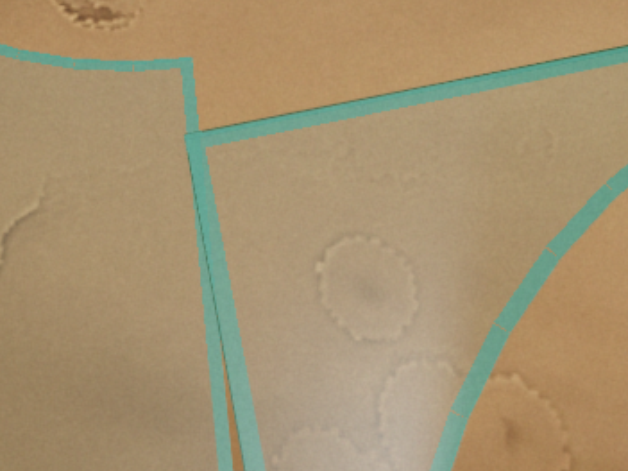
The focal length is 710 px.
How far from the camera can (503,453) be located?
12.2 centimetres

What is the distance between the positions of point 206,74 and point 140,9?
0.02 metres

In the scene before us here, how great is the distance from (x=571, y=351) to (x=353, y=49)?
7.3 cm

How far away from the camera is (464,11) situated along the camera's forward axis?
0.15 meters

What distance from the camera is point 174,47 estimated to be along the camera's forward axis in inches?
5.84

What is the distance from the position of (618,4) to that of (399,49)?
0.05 metres

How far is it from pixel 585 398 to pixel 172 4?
0.11 m

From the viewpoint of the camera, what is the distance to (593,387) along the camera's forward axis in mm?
125

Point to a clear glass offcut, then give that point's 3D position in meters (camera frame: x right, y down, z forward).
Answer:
(433, 264), at (0.015, 0.004, 0.091)

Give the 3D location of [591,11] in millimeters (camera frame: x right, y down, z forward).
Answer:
(57, -46, 149)

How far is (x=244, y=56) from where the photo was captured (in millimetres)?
147

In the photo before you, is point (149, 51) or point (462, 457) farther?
point (149, 51)

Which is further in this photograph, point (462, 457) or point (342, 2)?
point (342, 2)

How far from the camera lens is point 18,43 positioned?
0.15m

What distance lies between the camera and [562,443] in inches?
4.82

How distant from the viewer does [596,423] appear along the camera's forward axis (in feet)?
0.41

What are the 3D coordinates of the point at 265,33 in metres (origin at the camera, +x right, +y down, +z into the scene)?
(-0.010, -0.042, 0.149)
